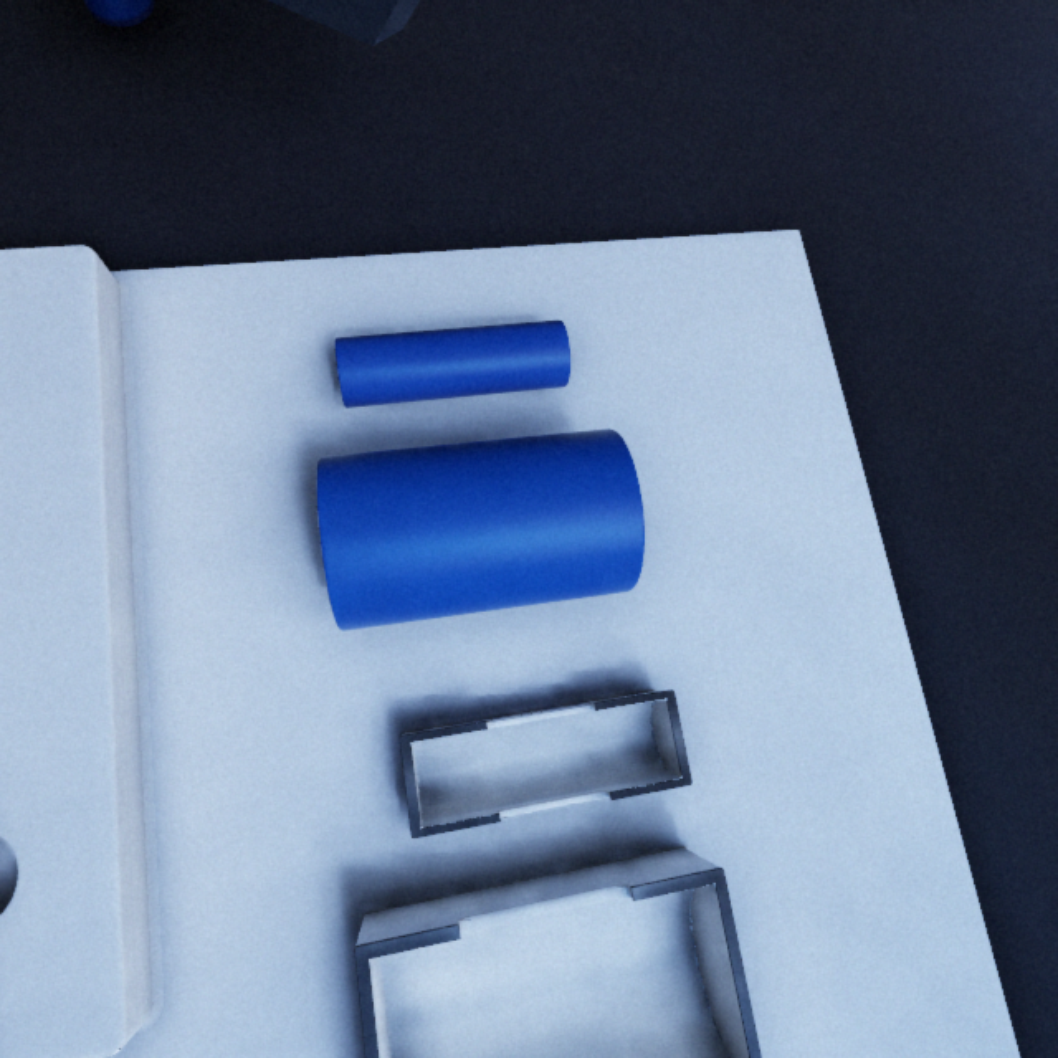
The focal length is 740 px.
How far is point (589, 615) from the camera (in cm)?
16.1
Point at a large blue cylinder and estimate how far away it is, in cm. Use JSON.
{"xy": [419, 518], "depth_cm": 12.7}
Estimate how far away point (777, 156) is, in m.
0.205
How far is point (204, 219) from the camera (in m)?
0.177
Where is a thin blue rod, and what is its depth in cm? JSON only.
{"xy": [442, 367], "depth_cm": 15.5}
